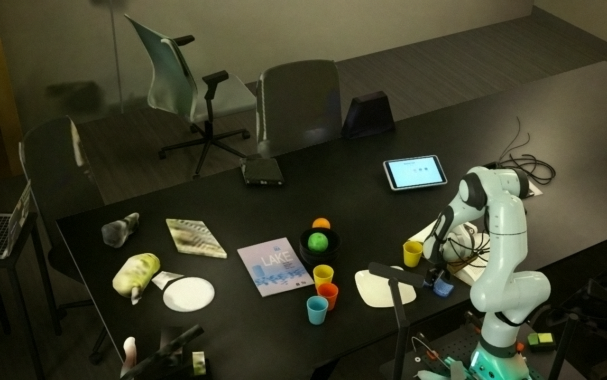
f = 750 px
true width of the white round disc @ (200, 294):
0.19 m
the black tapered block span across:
0.23 m
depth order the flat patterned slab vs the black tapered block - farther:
The black tapered block
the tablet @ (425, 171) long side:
0.27 m
